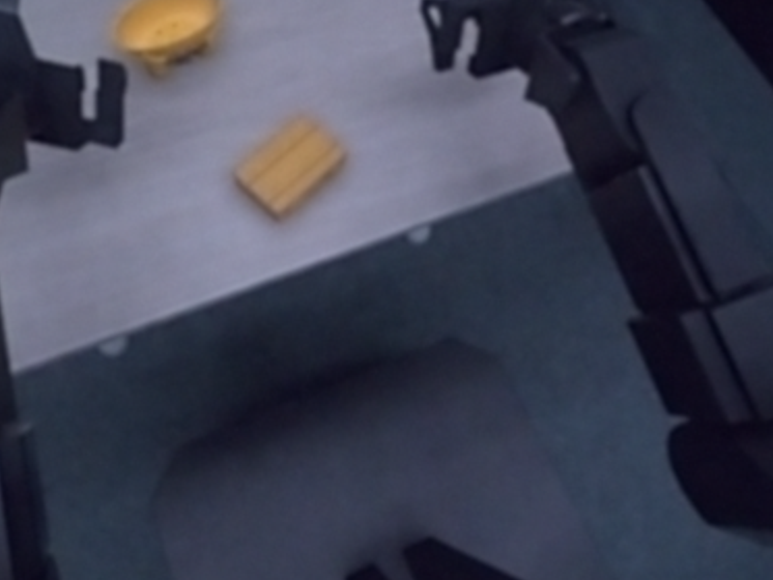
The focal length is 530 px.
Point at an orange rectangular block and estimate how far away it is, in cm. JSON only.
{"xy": [303, 148], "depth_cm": 56.1}
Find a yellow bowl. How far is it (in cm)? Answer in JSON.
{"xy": [160, 21], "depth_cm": 61.1}
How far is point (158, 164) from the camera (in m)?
0.577
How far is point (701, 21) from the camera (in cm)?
152.5
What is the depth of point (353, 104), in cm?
61.7
